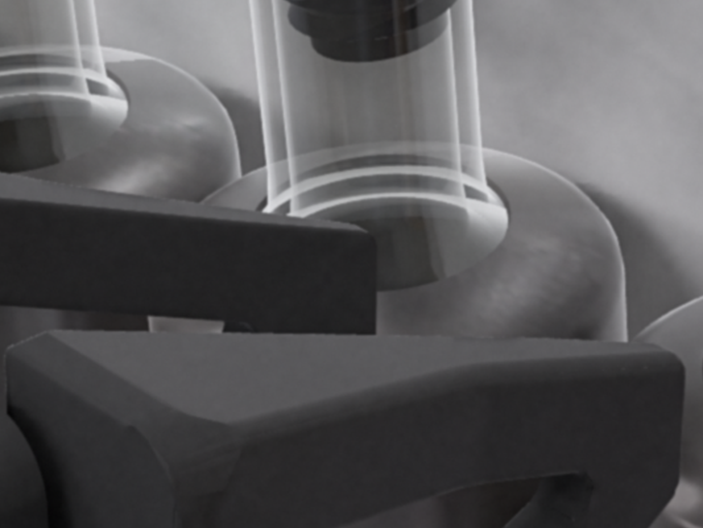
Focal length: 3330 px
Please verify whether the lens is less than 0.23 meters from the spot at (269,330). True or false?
False.
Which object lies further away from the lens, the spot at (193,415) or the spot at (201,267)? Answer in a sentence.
I'd go with the spot at (201,267).
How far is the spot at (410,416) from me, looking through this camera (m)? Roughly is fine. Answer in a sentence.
I'd estimate 0.25 meters.
